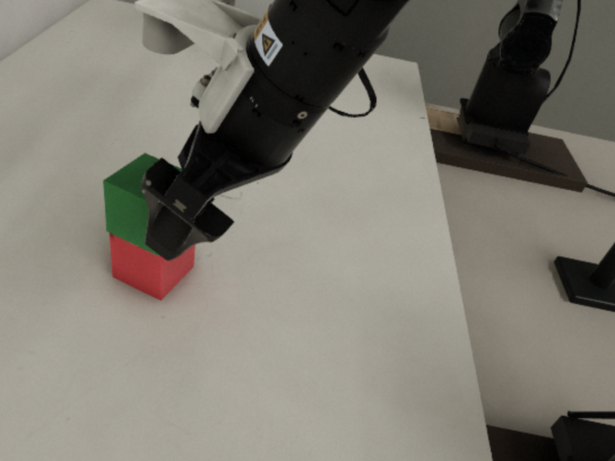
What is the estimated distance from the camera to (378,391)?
1.344 feet

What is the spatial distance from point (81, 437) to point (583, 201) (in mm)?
722

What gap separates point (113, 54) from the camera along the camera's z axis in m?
0.78

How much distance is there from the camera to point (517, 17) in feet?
2.40

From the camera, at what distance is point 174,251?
339mm

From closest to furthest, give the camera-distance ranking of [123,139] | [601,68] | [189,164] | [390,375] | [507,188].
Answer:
[189,164] → [390,375] → [123,139] → [507,188] → [601,68]

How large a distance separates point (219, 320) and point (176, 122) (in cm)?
32.4

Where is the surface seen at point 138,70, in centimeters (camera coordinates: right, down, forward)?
(-24.3, -23.0, 75.4)

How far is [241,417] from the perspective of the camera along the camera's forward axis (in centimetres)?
37.0

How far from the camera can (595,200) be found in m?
0.79

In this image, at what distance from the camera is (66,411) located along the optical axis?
0.35m

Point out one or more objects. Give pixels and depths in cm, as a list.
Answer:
- red cube (141, 277): 42.9 cm

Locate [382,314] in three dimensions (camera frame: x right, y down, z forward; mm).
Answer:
(66, 75, 474)

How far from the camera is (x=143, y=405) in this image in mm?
363

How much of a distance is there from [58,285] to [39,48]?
1.585 feet

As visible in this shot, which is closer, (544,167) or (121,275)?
(121,275)

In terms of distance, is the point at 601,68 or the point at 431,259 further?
the point at 601,68

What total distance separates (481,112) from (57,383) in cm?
66.9
